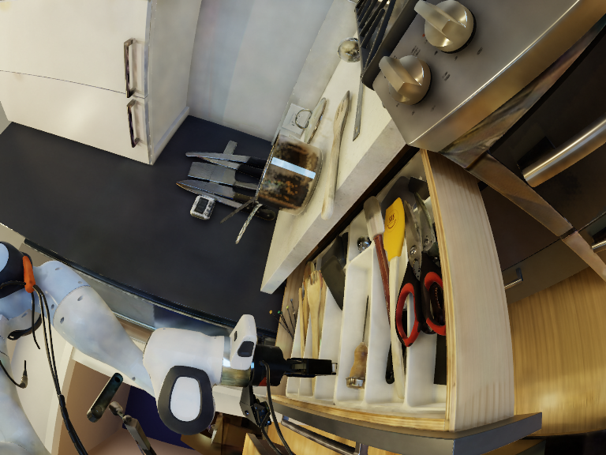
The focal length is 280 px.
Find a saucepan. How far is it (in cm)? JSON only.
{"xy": [288, 175], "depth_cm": 51.7}
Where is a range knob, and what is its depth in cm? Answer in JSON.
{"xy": [417, 73], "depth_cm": 21.0}
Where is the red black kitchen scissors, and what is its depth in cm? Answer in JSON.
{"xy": [423, 289], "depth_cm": 30.9}
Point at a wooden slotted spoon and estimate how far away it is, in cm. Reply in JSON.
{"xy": [338, 123], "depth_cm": 49.1}
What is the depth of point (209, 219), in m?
0.882
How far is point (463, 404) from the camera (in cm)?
16.8
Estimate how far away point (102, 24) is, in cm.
42.9
